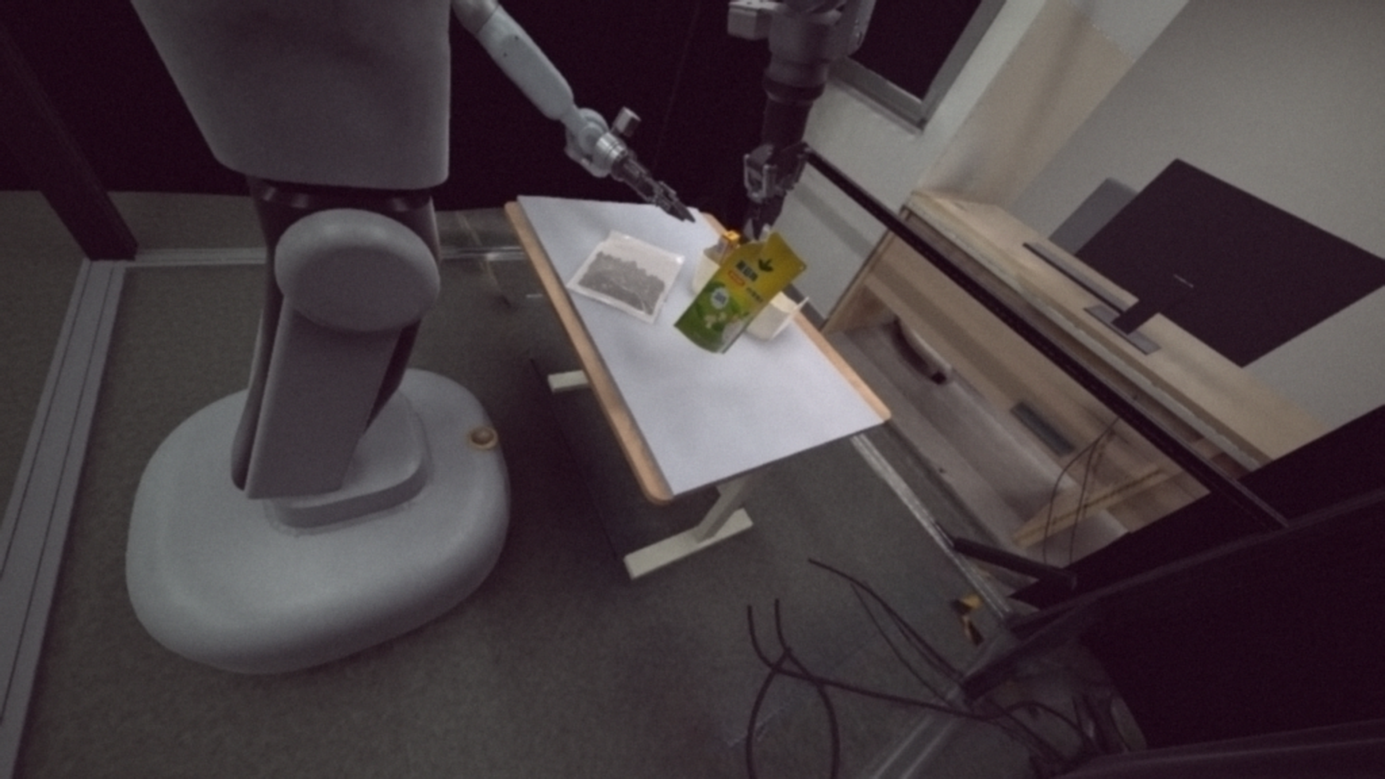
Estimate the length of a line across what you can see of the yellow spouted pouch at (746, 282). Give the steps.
Real size ≈ 20.7 cm
Opposite edges: (691, 341), (785, 243)
Apparent size = sqrt((785 - 691)^2 + (341 - 243)^2) = 136 px
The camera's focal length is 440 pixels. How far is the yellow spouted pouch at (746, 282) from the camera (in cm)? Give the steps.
Distance = focal length * real size / apparent size = 440 * 20.7 / 136 = 67.0 cm
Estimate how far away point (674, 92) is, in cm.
208.3
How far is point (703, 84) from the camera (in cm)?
210.7
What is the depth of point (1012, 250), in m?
1.668
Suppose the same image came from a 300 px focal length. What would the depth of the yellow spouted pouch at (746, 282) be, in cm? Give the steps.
Distance = focal length * real size / apparent size = 300 * 20.7 / 136 = 45.7 cm
